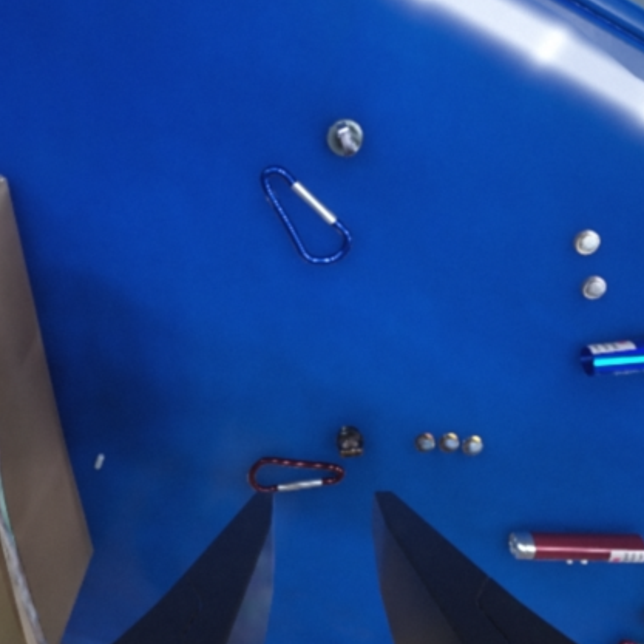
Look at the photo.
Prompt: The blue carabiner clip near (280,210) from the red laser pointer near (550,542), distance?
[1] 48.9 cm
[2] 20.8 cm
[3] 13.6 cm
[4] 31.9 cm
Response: [2]

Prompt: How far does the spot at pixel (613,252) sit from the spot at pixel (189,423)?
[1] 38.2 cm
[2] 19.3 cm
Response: [2]

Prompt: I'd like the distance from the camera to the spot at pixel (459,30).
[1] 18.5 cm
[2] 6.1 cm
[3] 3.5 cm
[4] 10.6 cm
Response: [1]

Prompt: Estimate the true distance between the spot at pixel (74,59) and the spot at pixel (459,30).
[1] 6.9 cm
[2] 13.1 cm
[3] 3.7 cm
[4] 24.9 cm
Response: [2]

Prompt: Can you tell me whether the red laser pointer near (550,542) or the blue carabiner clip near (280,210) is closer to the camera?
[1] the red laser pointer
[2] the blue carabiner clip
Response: [2]

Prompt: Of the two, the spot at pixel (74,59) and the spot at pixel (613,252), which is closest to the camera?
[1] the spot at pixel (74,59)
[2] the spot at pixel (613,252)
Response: [1]

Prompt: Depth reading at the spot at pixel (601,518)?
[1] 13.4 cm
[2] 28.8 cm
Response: [2]

